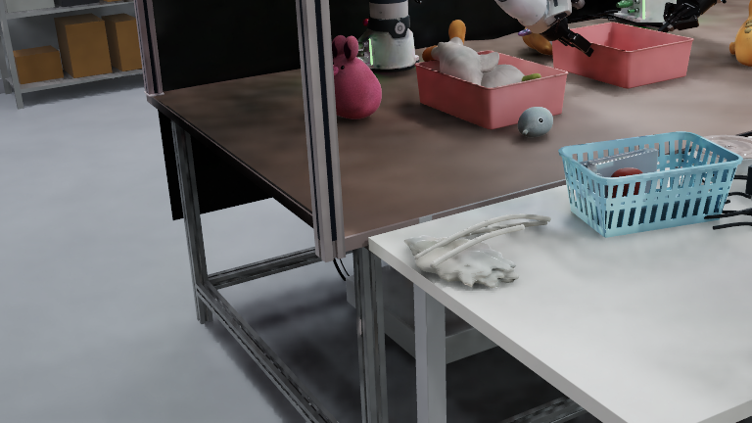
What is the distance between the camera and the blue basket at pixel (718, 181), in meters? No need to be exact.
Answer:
1.6
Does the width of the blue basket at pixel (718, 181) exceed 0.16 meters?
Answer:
yes
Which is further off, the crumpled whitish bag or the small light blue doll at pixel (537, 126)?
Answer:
small light blue doll
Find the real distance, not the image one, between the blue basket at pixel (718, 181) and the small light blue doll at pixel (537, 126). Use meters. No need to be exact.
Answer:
0.5
